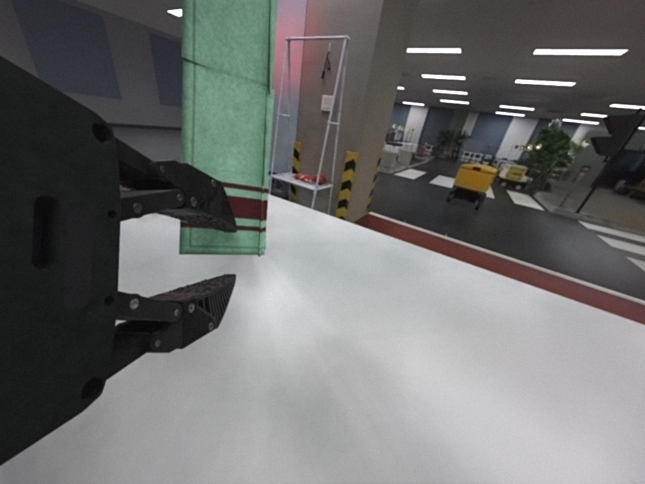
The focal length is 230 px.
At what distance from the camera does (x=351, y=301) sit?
0.325 metres

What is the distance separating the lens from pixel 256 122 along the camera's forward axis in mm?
211

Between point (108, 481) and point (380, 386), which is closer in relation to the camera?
point (108, 481)

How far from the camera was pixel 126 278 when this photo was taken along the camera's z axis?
12.05 inches

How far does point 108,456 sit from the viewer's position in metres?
0.156

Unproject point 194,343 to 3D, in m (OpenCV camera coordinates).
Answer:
(-0.133, 0.105, 0.237)

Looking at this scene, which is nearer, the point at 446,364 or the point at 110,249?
the point at 110,249

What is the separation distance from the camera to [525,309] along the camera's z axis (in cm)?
36.5

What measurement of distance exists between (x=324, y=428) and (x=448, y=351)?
0.172m

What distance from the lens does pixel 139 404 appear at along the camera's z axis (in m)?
0.185

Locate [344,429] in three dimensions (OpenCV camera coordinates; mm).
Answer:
(18, 155, 189)

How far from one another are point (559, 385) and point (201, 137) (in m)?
0.442

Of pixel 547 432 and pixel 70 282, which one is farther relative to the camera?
pixel 547 432

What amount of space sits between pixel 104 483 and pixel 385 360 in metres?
0.235

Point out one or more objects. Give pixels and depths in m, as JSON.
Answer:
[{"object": "rack", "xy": [308, 186], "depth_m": 2.093}]

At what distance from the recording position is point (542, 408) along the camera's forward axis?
0.742 feet

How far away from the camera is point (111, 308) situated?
0.215 feet
